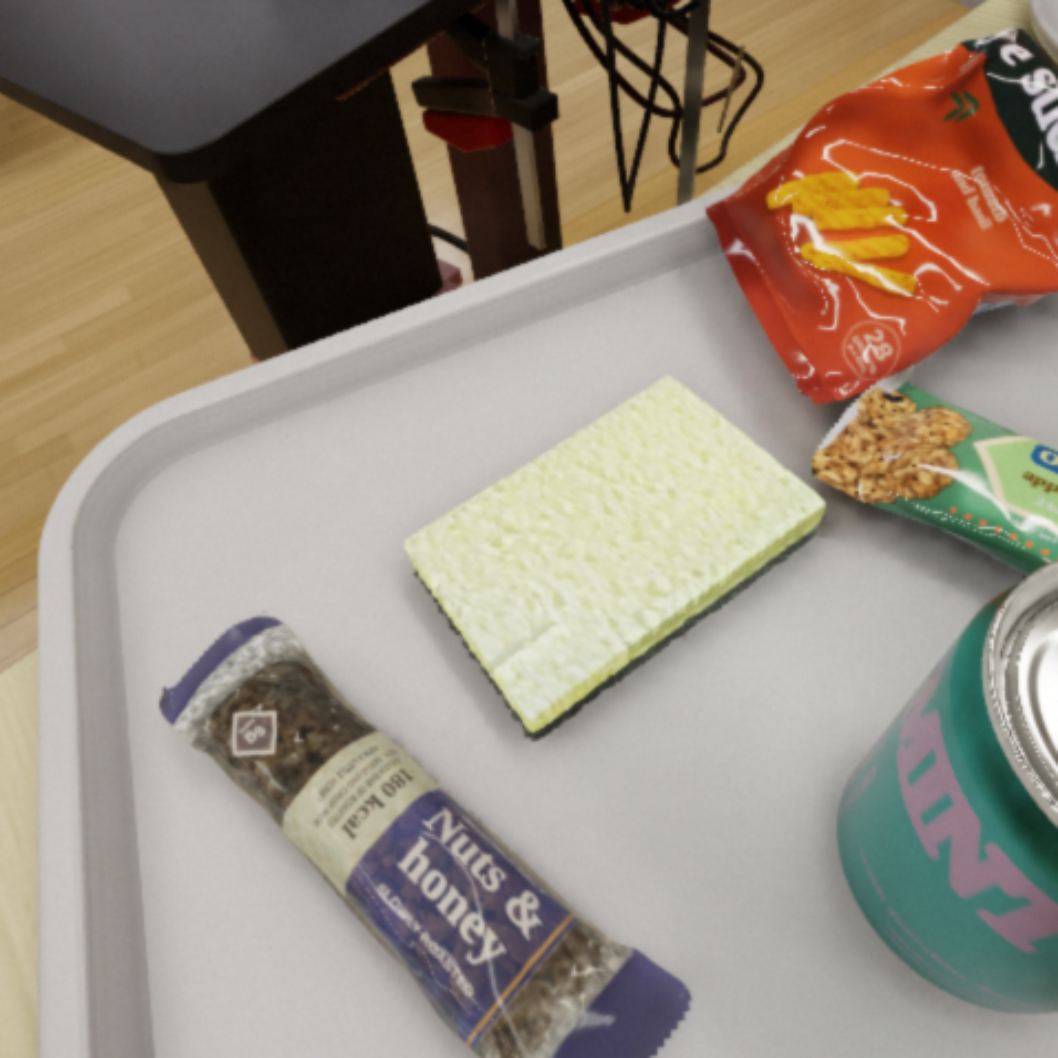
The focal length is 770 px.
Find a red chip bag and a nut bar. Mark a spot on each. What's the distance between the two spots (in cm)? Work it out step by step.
Red chip bag: pixel (1017, 187), depth ~ 25.5 cm
Nut bar: pixel (448, 904), depth ~ 17.9 cm
Difference across the image ~ 26.7 cm
Depth difference = 25.5 - 17.9 = 7.6 cm
Distance = sqrt(difference across the image**2 + depth difference**2) = sqrt(26.7**2 + 7.6**2) = 27.8 cm
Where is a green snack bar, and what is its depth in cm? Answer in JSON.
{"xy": [1036, 514], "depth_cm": 21.2}
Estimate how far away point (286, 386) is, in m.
0.307
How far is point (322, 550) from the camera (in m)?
0.269
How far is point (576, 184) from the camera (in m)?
1.610
